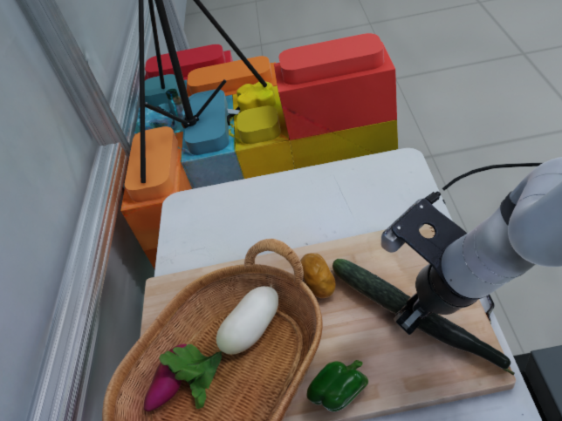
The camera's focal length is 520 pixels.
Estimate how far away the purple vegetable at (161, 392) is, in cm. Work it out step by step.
Real span: about 5.9 cm
Opposite edges: (154, 409), (171, 371)
Apparent span = sqrt((171 - 154)^2 + (409 - 371)^2) = 42 px
Distance from the camera = focal length * real span / apparent span = 520 * 5.9 / 42 = 73.0 cm
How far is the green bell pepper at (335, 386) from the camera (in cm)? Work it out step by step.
Real span: about 8.8 cm
Opposite edges: (317, 404), (361, 361)
Apparent span = sqrt((361 - 317)^2 + (404 - 361)^2) = 62 px
Distance from the camera = focal length * real span / apparent span = 520 * 8.8 / 62 = 73.8 cm
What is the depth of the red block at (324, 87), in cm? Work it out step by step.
Real span: about 30.3 cm
Opposite edges: (279, 96), (395, 73)
Apparent span = sqrt((395 - 279)^2 + (96 - 73)^2) = 118 px
Distance from the camera = focal length * real span / apparent span = 520 * 30.3 / 118 = 133.5 cm
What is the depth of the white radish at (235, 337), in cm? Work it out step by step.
Real span: about 18.6 cm
Opposite edges: (183, 379), (278, 305)
Apparent span = sqrt((278 - 183)^2 + (379 - 305)^2) = 120 px
Distance from the camera = focal length * real span / apparent span = 520 * 18.6 / 120 = 80.6 cm
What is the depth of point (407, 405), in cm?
74.9
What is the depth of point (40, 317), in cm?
102.2
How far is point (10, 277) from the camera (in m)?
0.952
